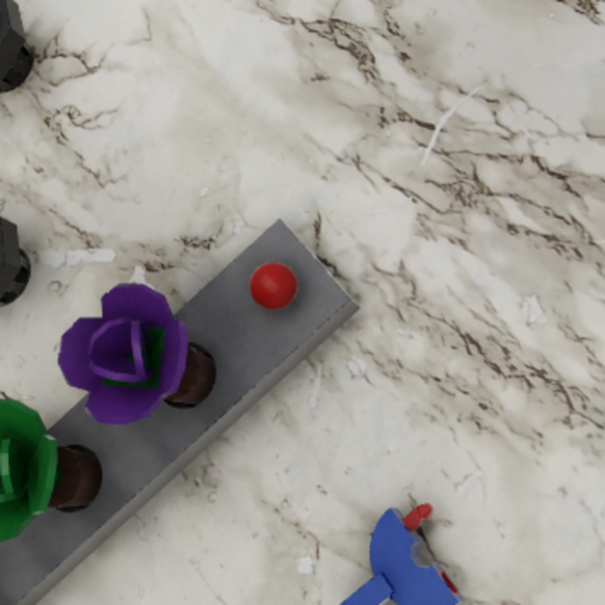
(1) I'm wondering how far the purple flower seen at (113, 362) is from the surface at (317, 126). (in meters)
Solution: Approximately 0.134 meters
(2) Estimate the distance between the camera and the surface at (317, 126). (in meters)
Solution: Approximately 0.416 meters
(3) I want to know how far the ball seen at (268, 280) is from the camera. (in meters)
Solution: Approximately 0.373 meters
(4) How far off is the surface at (212, 505) from whoever took this picture? (in meters)
Solution: Approximately 0.395 meters
(5) How far is the ball seen at (268, 280) to the surface at (208, 99)? (in meters)
Solution: Approximately 0.103 meters
(6) Please tell me whether the surface at (41, 70) or the surface at (190, 394) is farther from the camera.
Solution: The surface at (41, 70)
(7) I'd like to know how much farther the surface at (319, 138) is than the purple flower seen at (113, 362) from where the camera is. (in meters)
Solution: Approximately 0.069 meters
(8) camera to the surface at (208, 99) distance pls
(in meters)
Solution: Approximately 0.434 meters
